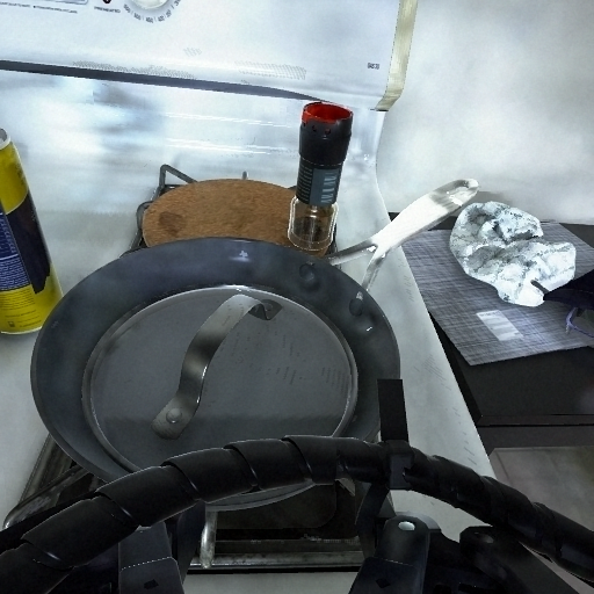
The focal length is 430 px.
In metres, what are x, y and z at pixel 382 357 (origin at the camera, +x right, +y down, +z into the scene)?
(0.053, 0.038, 0.272)

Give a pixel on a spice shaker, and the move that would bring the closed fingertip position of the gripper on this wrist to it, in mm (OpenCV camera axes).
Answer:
(326,136), offset (28, -193, 164)

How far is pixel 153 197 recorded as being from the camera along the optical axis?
52.2 centimetres

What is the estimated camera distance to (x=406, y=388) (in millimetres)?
346

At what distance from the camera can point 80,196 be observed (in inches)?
20.29

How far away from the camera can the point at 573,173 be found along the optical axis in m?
0.899

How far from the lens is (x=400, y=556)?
10.1cm

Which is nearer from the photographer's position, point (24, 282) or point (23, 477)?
point (23, 477)

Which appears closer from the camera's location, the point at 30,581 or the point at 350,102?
the point at 30,581

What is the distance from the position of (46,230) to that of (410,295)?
0.380 m

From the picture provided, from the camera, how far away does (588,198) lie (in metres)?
0.941

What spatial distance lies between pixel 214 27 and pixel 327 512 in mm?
494

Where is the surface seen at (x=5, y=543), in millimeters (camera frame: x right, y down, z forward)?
(-59, 50, 88)

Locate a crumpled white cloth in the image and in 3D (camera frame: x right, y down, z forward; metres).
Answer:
[507, 231], at (0.385, -0.120, 0.793)

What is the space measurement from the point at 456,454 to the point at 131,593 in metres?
0.257

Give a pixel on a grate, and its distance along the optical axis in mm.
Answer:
(210, 527), 220 mm

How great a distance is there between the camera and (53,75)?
54.4 centimetres

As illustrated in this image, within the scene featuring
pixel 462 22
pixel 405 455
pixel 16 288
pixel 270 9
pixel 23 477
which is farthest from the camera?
pixel 462 22

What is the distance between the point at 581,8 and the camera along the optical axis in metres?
0.706

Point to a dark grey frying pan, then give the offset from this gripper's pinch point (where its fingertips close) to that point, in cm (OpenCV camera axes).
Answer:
(64, 400), offset (-11.8, -1.6, 6.9)

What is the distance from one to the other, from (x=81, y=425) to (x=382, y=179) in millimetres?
773
